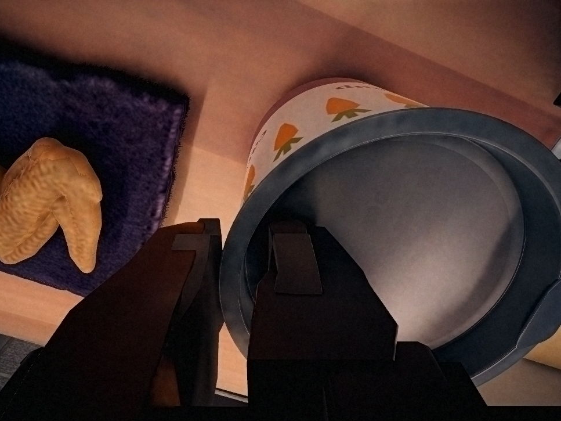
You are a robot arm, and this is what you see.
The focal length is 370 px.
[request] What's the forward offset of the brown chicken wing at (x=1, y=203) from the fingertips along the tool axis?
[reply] 48 millimeters
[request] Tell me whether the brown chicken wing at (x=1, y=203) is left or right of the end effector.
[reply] left
